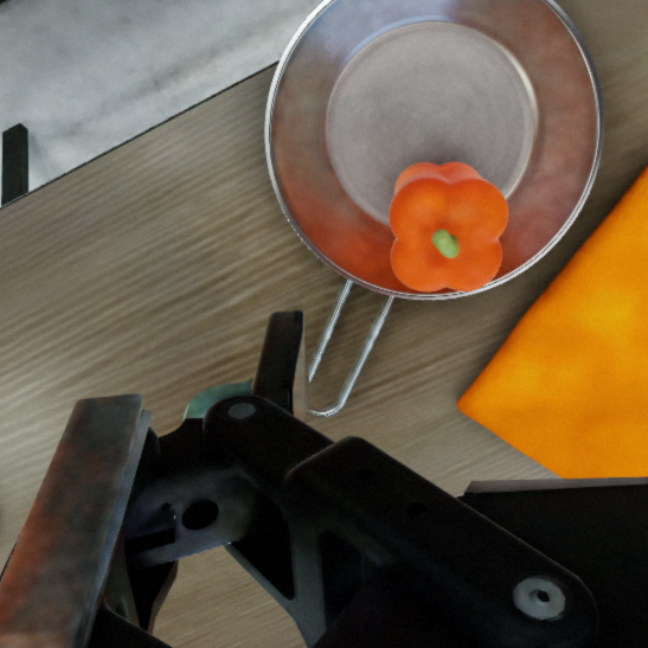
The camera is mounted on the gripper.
check: width of the orange bell pepper at (425, 250) < 0.06 m? Reply YES or NO.

YES.

camera to the orange bell pepper at (425, 250) distance pls
Report lengths in meters. Roughly is fine.

0.26 m.

Please report the distance between the lens and the silver frying pan at (364, 88). Report lengths in meters. Roughly is fine.

0.29 m.

